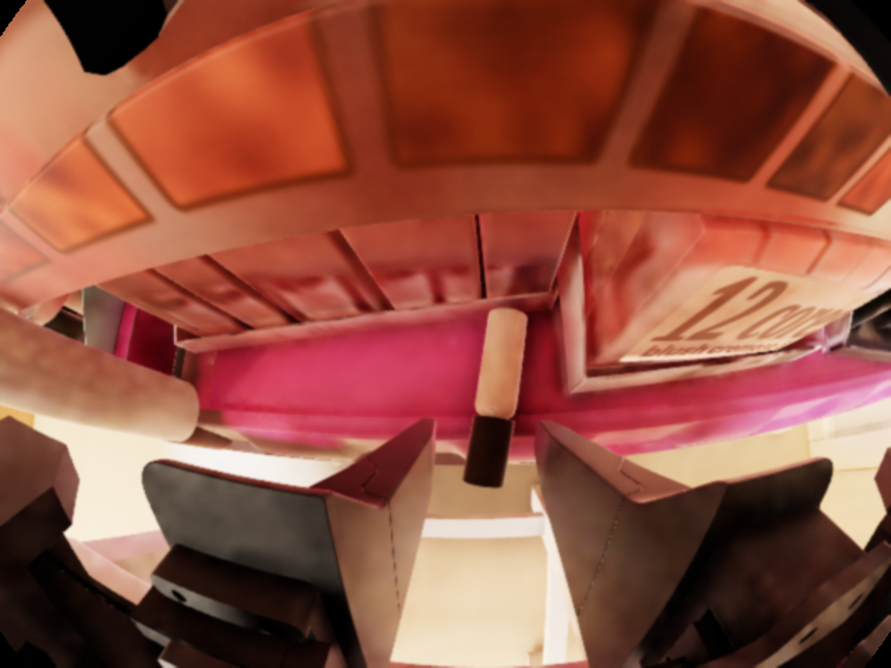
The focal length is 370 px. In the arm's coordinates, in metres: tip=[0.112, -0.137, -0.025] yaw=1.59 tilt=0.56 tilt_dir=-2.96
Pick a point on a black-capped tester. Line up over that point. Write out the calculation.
Black-capped tester: pixel (494, 398)
Spot straight below the gripper: (486, 438)
Gap right in the picture ≈ 0.003 m
Gap up in the picture ≈ 0.013 m
Picture right, in the arm's axes = (cos(yaw), sin(yaw)) = (cos(1.59), sin(1.59)) = (-0.019, 1.000)
Picture up, in the arm's axes = (-sin(yaw), cos(yaw)) = (-1.000, -0.019)
Move = gap right × picture right + gap up × picture up = 0.003 × (-0.019, 1.000) + 0.013 × (-1.000, -0.019) = (-0.013, 0.003) m
Goal = tip + move = (0.112, -0.137) + (-0.013, 0.003) = (0.099, -0.134) m
Distance to move = √((-0.013)² + 0.003²) = 0.013 m
Lined up already (within 0.02 m)? 0.013 < 0.02, so yes
